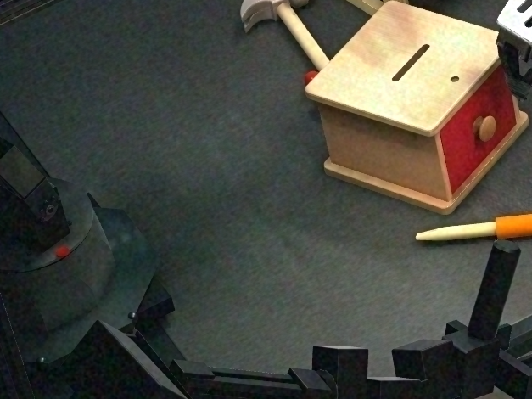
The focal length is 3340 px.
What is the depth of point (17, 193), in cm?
296.5
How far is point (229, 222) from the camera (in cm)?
317.4
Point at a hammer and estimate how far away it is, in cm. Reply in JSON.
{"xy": [266, 8], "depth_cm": 338.8}
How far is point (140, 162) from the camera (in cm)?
326.1
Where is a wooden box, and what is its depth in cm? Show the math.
Location: (413, 117)
Endpoints: (349, 183), (485, 28)
Size in pixels = √((485 − 349)² + (183 − 28)²) = 206 px
Real size ≈ 19.7 cm
Depth = focal length × real size / size in pixels = 3340 × 19.7 / 206 = 319.4 cm
